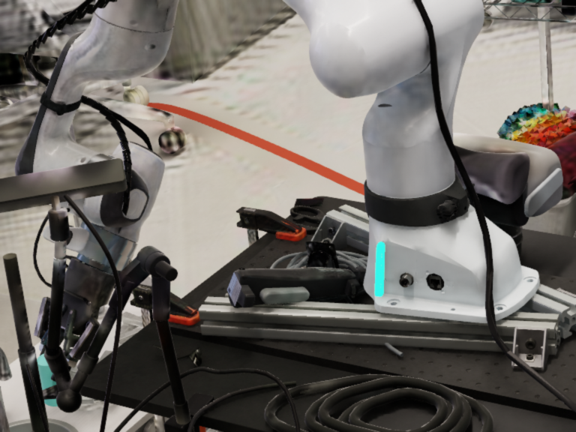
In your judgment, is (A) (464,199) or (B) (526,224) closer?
(A) (464,199)

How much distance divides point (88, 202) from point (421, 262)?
20.73 inches

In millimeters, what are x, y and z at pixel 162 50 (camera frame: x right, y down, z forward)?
(-169, -222, 2370)

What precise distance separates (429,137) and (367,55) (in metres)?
0.16

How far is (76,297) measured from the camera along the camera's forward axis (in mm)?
2555

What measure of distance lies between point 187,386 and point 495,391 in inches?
15.16

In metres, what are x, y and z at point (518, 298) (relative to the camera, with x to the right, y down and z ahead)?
(0.282, 0.101, 2.164)

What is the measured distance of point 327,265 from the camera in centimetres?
234.4

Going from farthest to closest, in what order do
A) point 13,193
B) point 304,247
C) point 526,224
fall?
point 526,224 > point 304,247 > point 13,193

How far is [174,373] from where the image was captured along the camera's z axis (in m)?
2.07

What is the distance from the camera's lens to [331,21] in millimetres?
2038

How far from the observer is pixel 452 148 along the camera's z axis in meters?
2.13

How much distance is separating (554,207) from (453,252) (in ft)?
4.73

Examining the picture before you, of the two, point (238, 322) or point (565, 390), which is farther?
point (238, 322)

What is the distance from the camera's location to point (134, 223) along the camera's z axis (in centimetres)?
251.1

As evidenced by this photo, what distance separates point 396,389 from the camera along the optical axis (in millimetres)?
2087

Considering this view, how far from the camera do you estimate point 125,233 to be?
99.66 inches

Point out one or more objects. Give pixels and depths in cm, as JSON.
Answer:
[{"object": "black scissors", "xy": [319, 217], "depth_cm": 258.0}]
